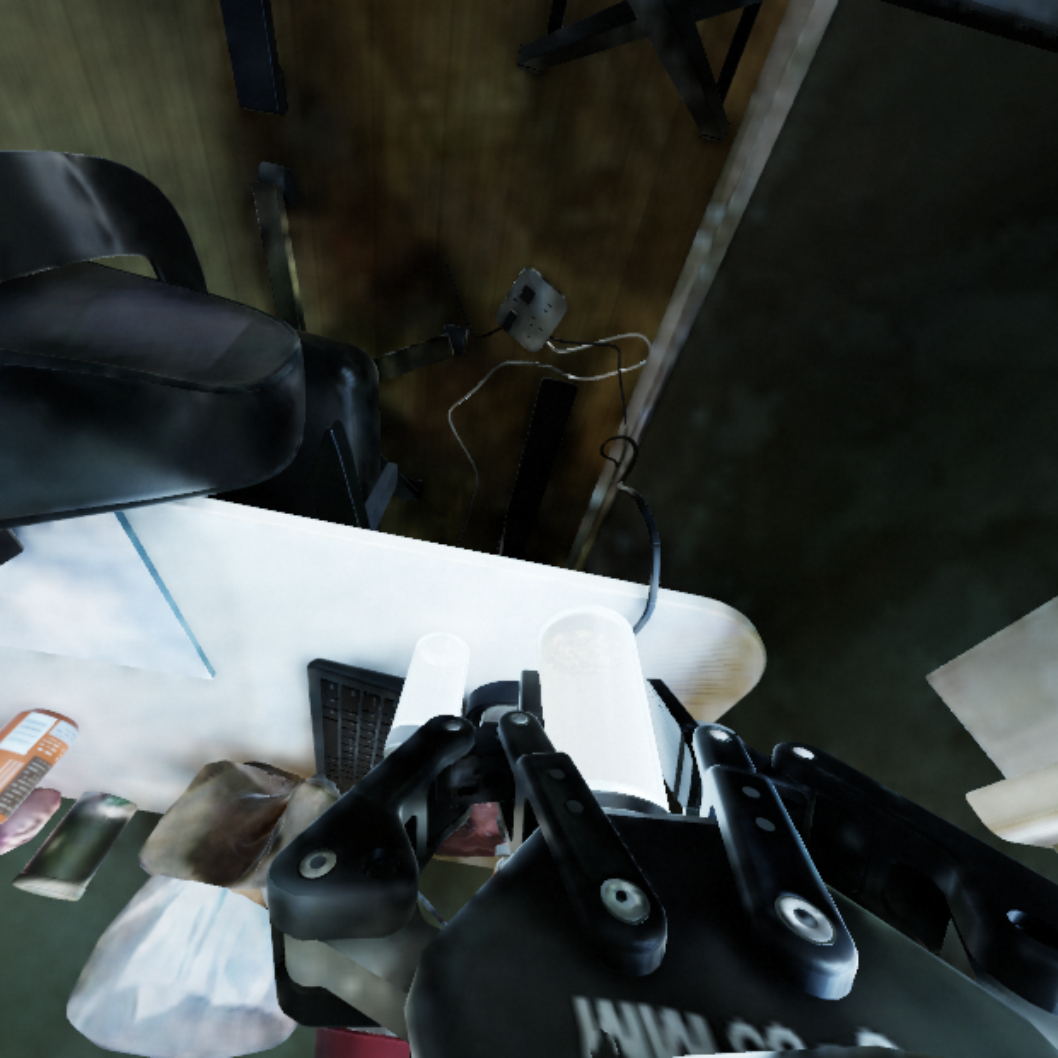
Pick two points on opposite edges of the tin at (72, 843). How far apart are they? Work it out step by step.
True span ≈ 9.1 cm
Edge pixels: (54, 829), (98, 865)
Span in pixels = √((98 - 54)² + (865 - 829)²) = 57 px
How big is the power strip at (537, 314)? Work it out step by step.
True span ≈ 10.4 cm
Edge pixels: (508, 293), (555, 327)
Span in pixels = √((555 - 508)² + (327 - 293)²) = 58 px
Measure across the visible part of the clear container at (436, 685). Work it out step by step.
True span ≈ 4.2 cm
Edge pixels: (406, 677), (464, 693)
Span in pixels = √((464 - 406)² + (693 - 677)²) = 60 px
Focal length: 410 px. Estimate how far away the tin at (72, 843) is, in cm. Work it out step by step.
Depth = focal length × true span / span in pixels = 410 × 9.1 / 57 = 65.5 cm
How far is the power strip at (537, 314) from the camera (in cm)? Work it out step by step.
Depth = focal length × true span / span in pixels = 410 × 10.4 / 58 = 73.5 cm
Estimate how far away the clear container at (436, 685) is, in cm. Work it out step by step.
Depth = focal length × true span / span in pixels = 410 × 4.2 / 60 = 28.7 cm
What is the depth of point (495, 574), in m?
0.265
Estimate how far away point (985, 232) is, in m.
0.263
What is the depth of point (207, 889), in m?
0.638
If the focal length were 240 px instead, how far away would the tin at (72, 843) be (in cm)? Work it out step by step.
Depth = focal length × true span / span in pixels = 240 × 9.1 / 57 = 38.3 cm
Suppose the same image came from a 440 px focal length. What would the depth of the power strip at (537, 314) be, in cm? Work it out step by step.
Depth = focal length × true span / span in pixels = 440 × 10.4 / 58 = 78.9 cm
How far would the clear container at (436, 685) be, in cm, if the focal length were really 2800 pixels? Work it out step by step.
Depth = focal length × true span / span in pixels = 2800 × 4.2 / 60 = 196.0 cm
